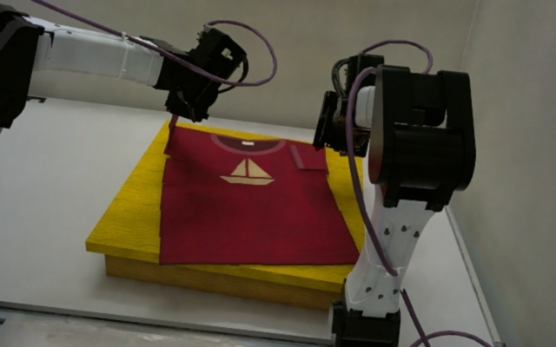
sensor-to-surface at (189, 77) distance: 0.79 metres
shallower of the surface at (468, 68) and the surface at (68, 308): The surface at (68, 308)
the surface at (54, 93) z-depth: 1.41 metres
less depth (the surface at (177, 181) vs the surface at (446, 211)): The surface at (177, 181)
